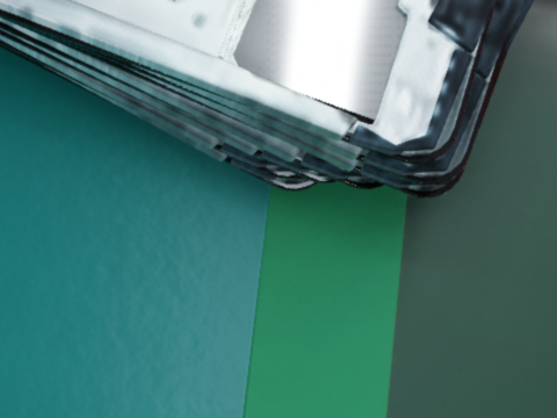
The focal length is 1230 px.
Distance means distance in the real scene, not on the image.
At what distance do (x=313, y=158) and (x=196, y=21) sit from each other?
37mm

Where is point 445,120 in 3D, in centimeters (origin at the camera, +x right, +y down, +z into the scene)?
(3.2, -1.7, 23.7)

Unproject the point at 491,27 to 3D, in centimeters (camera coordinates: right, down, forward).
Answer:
(4.3, -3.7, 24.8)

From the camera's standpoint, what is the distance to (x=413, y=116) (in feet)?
0.777

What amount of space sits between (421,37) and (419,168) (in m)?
0.026

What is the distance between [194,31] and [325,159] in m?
0.037

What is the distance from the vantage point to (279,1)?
238mm

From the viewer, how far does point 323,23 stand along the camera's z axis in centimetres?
23.9

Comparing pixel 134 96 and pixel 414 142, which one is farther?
pixel 134 96

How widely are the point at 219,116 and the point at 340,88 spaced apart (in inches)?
1.03

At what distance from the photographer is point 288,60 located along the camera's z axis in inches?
9.29

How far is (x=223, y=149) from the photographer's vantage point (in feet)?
0.847

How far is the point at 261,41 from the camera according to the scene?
236 millimetres

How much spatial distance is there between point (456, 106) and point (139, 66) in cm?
6.2

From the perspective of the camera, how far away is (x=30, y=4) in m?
0.227

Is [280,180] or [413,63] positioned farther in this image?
[280,180]

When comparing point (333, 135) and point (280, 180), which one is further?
point (280, 180)

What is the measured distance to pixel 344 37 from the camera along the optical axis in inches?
9.41

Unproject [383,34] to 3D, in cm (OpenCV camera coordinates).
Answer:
(2.1, -3.4, 24.0)

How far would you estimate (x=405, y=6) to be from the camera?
241mm

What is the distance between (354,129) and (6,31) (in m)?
0.075
